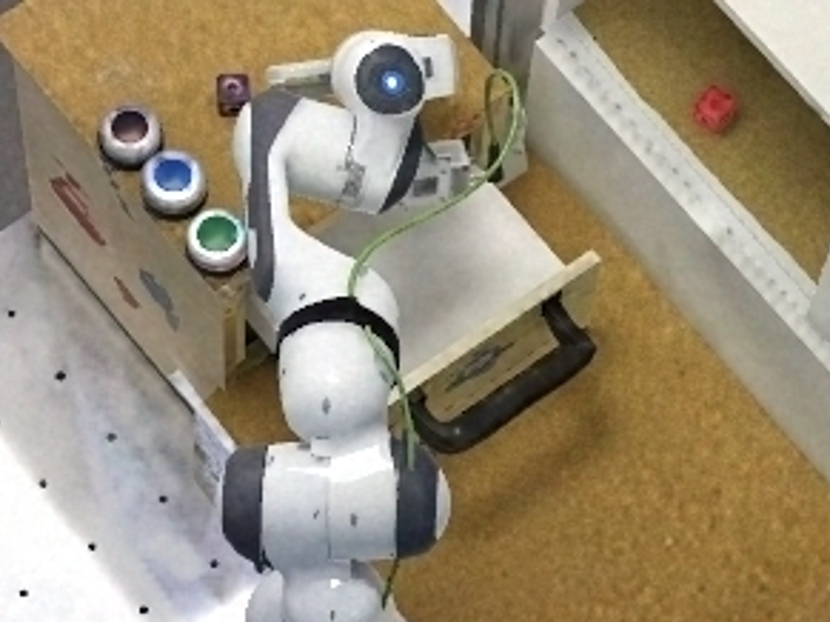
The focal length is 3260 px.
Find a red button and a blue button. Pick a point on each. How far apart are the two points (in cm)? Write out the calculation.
Red button: at (141, 155), depth ~ 347.1 cm
Blue button: at (178, 209), depth ~ 344.9 cm
Offset across the image ~ 7.2 cm
Depth offset = 347.1 - 344.9 = 2.2 cm
Straight-line distance = sqrt(offset across the image**2 + depth offset**2) = sqrt(7.2**2 + 2.2**2) = 7.5 cm
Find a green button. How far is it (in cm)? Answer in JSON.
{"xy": [221, 263], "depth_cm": 342.3}
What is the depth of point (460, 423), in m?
3.465
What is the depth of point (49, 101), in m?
3.538
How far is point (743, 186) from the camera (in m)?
3.528
